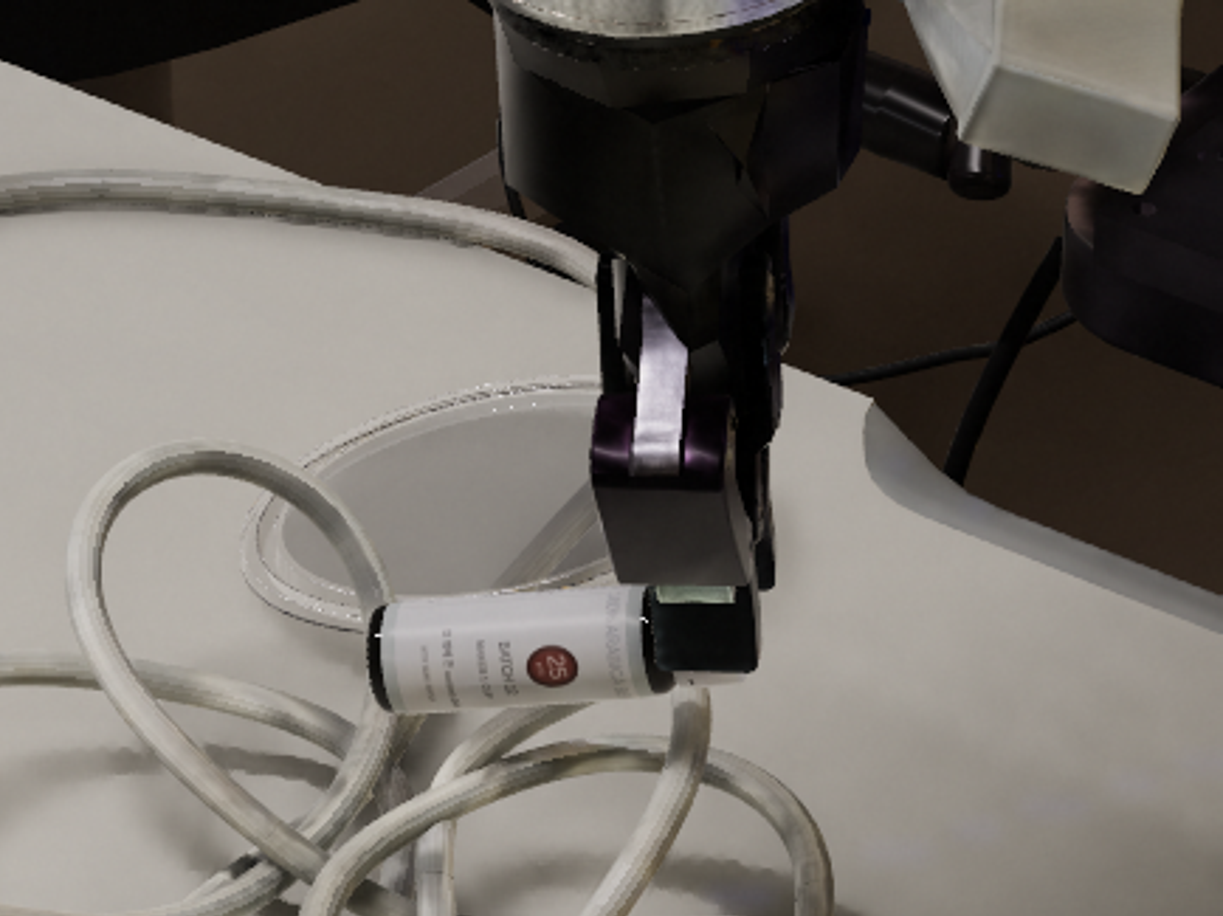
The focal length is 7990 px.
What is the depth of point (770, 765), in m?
1.84
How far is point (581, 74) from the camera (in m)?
1.54
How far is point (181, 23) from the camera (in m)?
2.68
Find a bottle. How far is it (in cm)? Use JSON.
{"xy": [508, 655], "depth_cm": 167.7}
